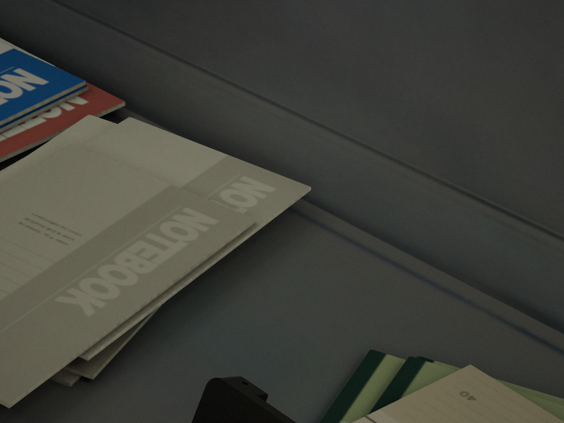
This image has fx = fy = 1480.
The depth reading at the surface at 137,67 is 965 mm.
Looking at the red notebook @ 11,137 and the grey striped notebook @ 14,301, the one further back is the red notebook.
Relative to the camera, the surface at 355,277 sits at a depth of 825 mm.
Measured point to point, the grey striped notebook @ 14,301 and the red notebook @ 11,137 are 196 mm apart.
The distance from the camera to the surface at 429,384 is 711 mm.
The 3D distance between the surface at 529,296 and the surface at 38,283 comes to 263 mm.
